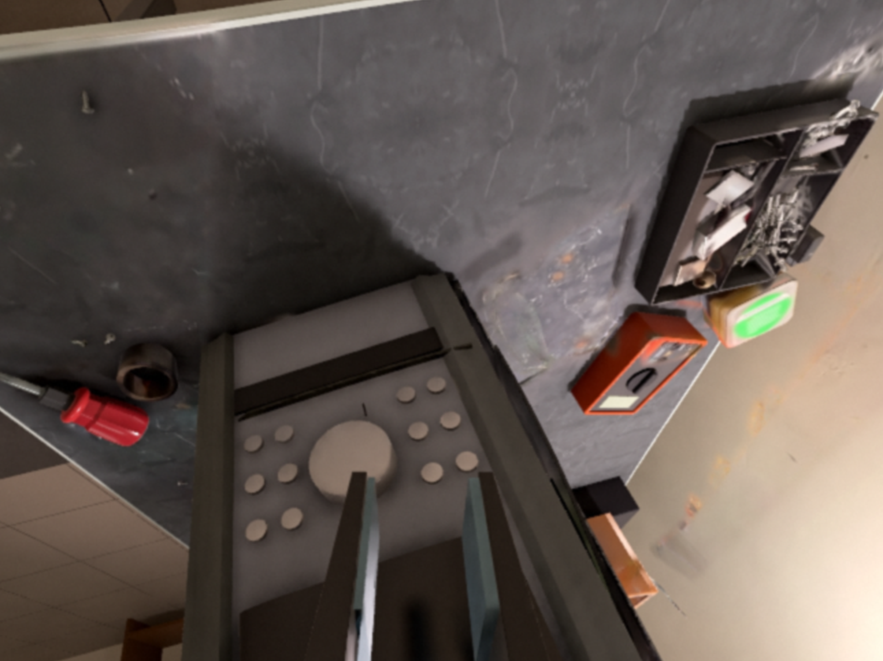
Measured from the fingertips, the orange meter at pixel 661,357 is 14 inches away.
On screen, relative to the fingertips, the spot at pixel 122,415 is higher.
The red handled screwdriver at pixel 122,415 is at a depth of 13 inches.
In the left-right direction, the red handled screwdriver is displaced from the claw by 8 inches left.
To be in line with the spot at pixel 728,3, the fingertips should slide 6 inches right.
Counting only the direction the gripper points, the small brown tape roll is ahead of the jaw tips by 6 inches.
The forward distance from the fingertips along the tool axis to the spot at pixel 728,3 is 9 inches.
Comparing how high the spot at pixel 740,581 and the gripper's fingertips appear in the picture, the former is lower.
